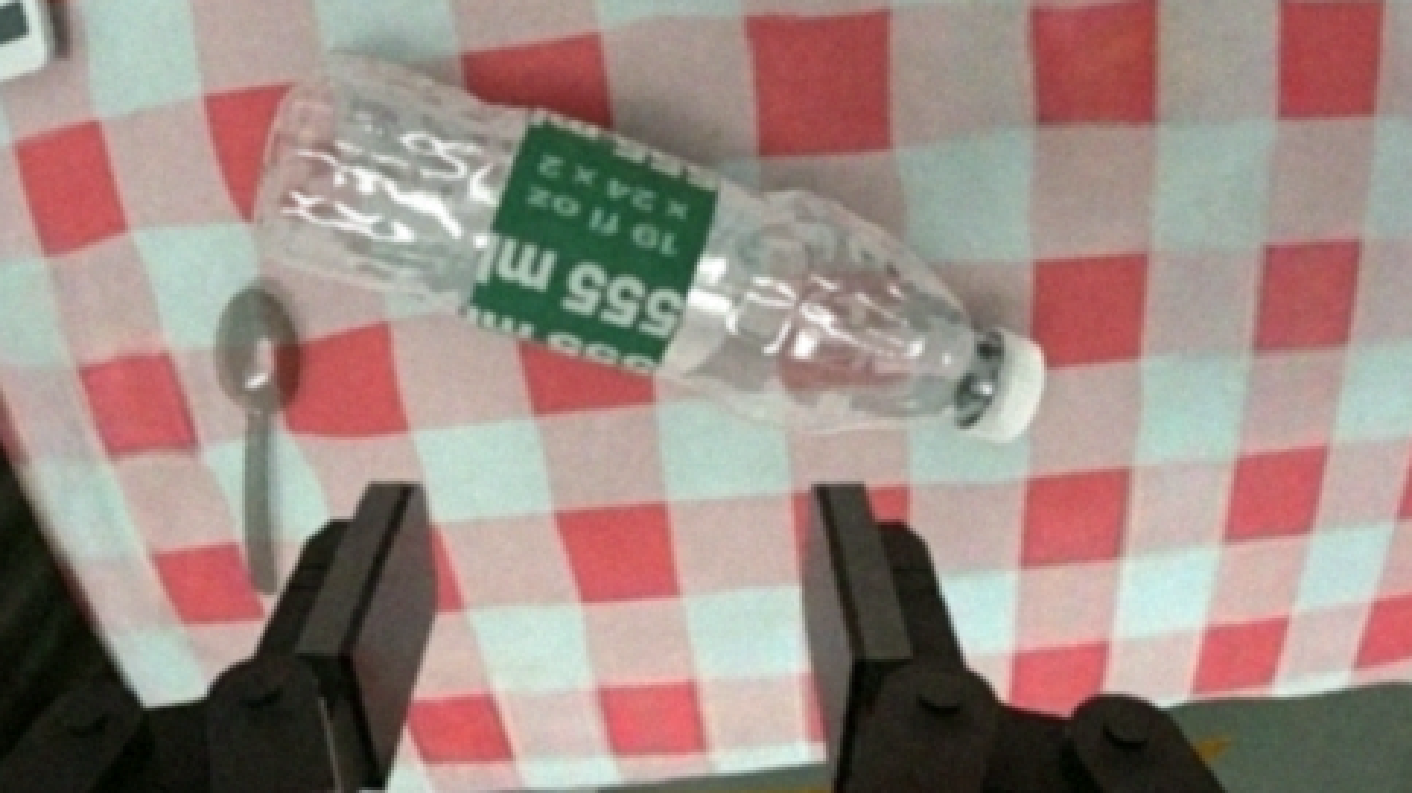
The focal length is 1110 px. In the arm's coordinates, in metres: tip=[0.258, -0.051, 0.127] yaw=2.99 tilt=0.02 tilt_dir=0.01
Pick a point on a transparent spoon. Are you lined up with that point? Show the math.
Transparent spoon: at (240, 322)
Spot straight below the gripper: (652, 216)
Error right in the image ~ -0.133 m
Error up in the image ~ -0.050 m
Image right, in the arm's axes = (cos(yaw), sin(yaw)) = (cos(2.99), sin(2.99)) = (-0.989, 0.151)
Image up, in the arm's axes = (-sin(yaw), cos(yaw)) = (-0.151, -0.989)
Move = error right * image right + error up * image up = -0.133 * (-0.989, 0.151) + (-0.050) * (-0.151, -0.989) = (0.139, 0.029) m
Target = tip + move = (0.258, -0.051) + (0.139, 0.029) = (0.397, -0.022) m
Distance to move = sqrt(0.139**2 + 0.029**2) = 0.142 m
Lined up (within 0.02 m)? 0.142 >= 0.02, so no
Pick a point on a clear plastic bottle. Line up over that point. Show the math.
Clear plastic bottle: at (526, 260)
Spot straight below the gripper: (652, 216)
Error right in the image ~ -0.029 m
Error up in the image ~ -0.007 m
Image right, in the arm's axes = (cos(yaw), sin(yaw)) = (cos(2.99), sin(2.99)) = (-0.989, 0.151)
Image up, in the arm's axes = (-sin(yaw), cos(yaw)) = (-0.151, -0.989)
Move = error right * image right + error up * image up = -0.029 * (-0.989, 0.151) + (-0.007) * (-0.151, -0.989) = (0.030, 0.003) m
Target = tip + move = (0.258, -0.051) + (0.030, 0.003) = (0.288, -0.048) m
Distance to move = sqrt(0.030**2 + 0.003**2) = 0.030 m
Lined up before moving (within 0.02 m)? 0.030 >= 0.02, so no
